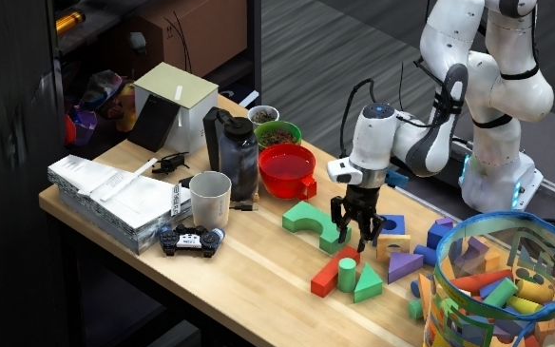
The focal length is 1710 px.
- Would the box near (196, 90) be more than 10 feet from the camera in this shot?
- Yes.
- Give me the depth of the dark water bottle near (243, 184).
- 13.4 feet.
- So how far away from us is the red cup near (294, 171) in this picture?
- 13.6 feet.
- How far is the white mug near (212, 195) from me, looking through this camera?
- 13.3 feet.
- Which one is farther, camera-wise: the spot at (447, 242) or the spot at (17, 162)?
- The spot at (17, 162).
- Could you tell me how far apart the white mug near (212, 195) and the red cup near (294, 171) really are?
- 0.7 feet.
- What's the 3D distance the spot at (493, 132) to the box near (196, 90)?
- 2.4 feet.
